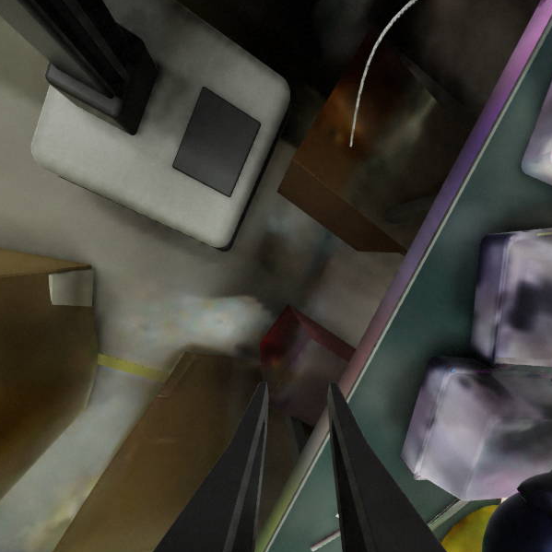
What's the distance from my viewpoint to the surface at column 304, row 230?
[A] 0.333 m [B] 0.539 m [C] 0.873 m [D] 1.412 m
[C]
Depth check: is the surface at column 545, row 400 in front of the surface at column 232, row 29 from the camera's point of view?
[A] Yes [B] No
[A]
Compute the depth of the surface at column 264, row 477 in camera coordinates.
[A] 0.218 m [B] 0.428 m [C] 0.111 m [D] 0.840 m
[B]
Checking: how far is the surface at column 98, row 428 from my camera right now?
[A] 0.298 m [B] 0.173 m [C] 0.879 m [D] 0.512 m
[C]
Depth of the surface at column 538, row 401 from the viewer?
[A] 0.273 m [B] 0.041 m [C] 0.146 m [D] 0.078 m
[C]
